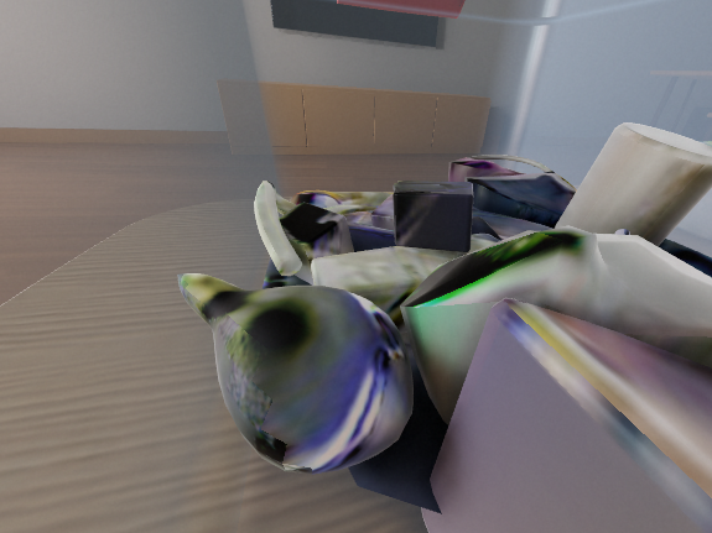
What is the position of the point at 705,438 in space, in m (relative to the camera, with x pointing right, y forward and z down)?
(0.032, 0.023, 0.016)

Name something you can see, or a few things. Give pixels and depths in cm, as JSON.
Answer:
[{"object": "purple packet", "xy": [482, 167], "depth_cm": 20.4}, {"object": "pale green curved strip", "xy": [265, 208], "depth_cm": 13.4}]

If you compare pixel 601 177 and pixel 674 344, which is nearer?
pixel 674 344

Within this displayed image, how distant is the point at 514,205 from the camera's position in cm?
16.9

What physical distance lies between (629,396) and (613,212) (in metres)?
0.120

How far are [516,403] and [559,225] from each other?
0.443 ft

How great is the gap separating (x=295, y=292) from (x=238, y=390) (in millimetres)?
21

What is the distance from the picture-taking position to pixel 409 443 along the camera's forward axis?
0.238ft

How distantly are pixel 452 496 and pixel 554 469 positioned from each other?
3.2 cm

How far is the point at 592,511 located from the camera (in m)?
0.027

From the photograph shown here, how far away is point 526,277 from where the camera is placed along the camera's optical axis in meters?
0.041

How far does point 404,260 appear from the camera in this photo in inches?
3.91

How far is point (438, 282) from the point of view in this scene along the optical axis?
0.058 meters

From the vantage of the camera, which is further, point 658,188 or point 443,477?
point 658,188

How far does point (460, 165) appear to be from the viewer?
0.702 feet

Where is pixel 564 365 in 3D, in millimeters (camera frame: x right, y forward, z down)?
(23, 30, 11)

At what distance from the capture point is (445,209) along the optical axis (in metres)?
0.094
